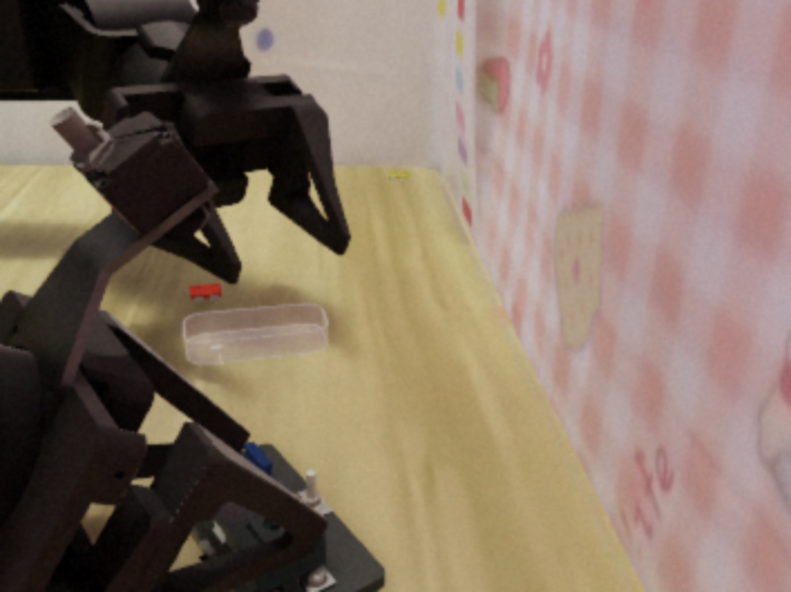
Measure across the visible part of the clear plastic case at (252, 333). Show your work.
Real span ≈ 8.2 cm
Opposite edges: (183, 340), (328, 327)
Span in pixels = √((328 - 183)² + (340 - 327)²) = 146 px
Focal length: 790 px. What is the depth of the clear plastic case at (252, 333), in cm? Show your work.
Distance = focal length · real span / span in pixels = 790 · 8.2 / 146 = 44.4 cm
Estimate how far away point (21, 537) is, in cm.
20.7
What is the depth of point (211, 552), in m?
0.294
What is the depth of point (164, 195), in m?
0.224
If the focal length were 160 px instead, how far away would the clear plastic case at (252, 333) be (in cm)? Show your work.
Distance = focal length · real span / span in pixels = 160 · 8.2 / 146 = 9.0 cm
